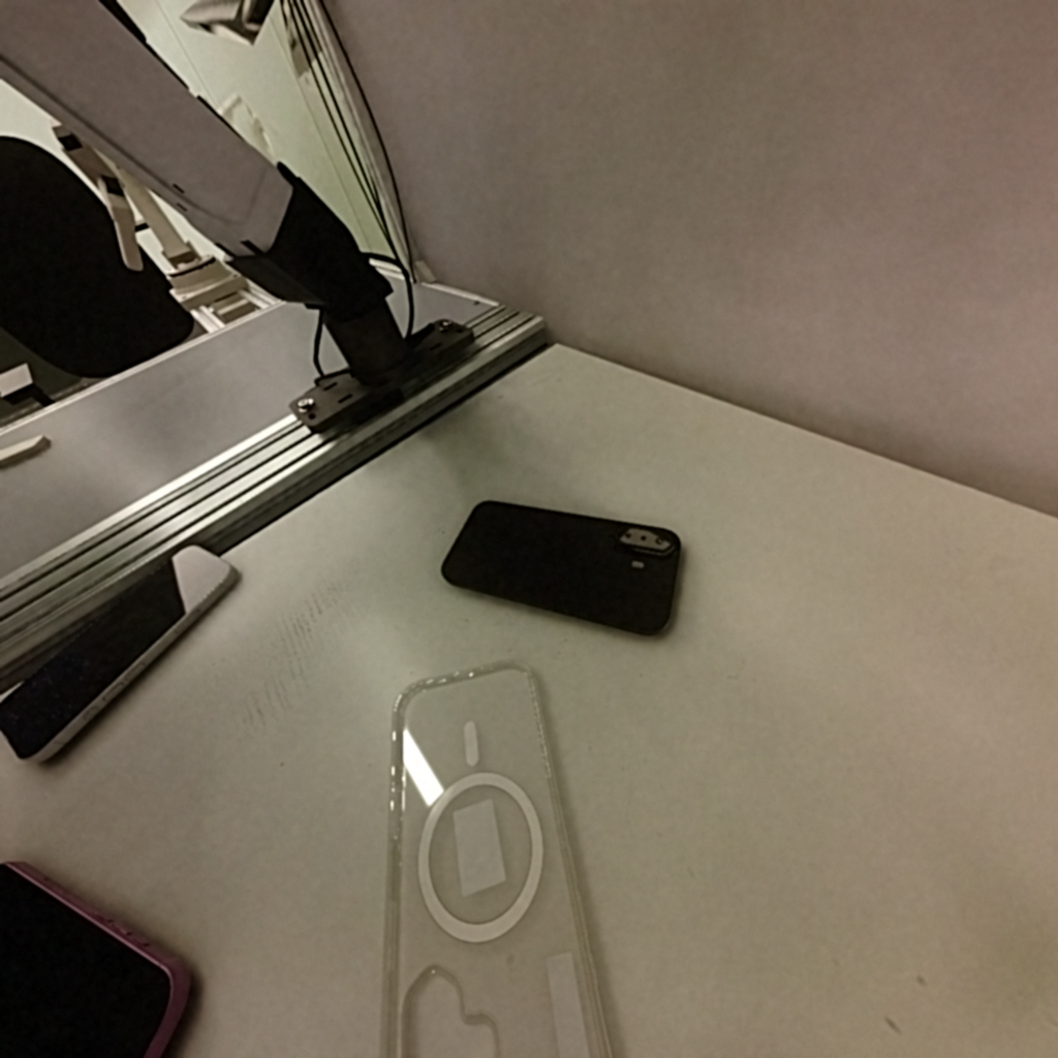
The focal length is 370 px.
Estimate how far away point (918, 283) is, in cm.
19.6
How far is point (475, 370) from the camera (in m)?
0.428
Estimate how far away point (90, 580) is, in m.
0.305
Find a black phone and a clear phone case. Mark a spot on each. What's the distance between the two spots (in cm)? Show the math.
Black phone: pixel (631, 598), depth ≈ 21.1 cm
Clear phone case: pixel (502, 862), depth ≈ 15.6 cm
Offset in the image plane ≈ 12.2 cm
Depth offset = 21.1 - 15.6 = 5.5 cm
Straight-line distance = √(offset in the image plane² + depth offset²) = √(12.2² + 5.5²) = 13.4 cm
